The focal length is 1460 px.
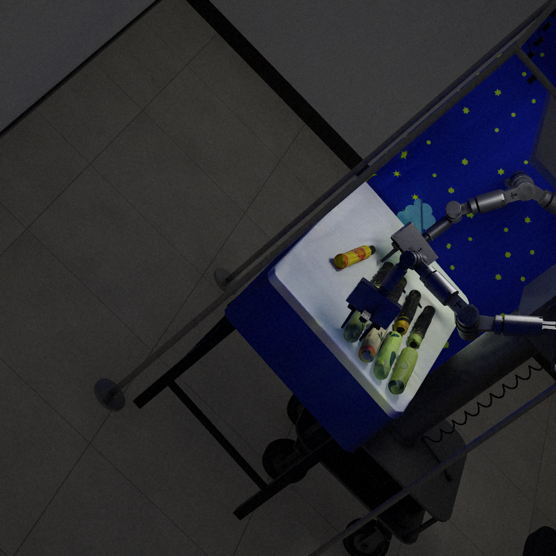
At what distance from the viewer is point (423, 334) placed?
4.798 meters

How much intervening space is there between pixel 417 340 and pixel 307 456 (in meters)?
0.518

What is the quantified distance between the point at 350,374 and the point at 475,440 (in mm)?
425

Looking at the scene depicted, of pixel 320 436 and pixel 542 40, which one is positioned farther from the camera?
pixel 320 436

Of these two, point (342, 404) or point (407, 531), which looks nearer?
point (342, 404)

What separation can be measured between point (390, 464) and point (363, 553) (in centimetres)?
44.9

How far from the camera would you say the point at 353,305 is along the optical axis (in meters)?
4.449

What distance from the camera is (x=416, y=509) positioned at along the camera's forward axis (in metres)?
5.149

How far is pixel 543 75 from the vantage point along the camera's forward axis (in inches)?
153.46

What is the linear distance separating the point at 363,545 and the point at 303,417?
0.510 metres

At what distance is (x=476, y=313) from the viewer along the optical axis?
4.336m

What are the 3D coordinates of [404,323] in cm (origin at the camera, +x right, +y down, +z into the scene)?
(41.0, 14.7, 473.8)

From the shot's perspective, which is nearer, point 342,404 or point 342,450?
point 342,404

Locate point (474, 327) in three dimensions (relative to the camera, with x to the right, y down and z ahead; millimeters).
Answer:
(588, 148, 4356)

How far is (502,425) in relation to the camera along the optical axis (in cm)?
429.7

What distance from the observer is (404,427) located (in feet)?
16.421

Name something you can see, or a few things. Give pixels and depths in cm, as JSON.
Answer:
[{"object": "yellow cylinder", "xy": [343, 258], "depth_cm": 470.4}, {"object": "light green cylinder", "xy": [408, 357], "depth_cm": 459.5}, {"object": "folded umbrella", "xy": [417, 330], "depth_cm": 478.9}]

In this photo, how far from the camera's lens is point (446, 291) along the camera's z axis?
435.7cm
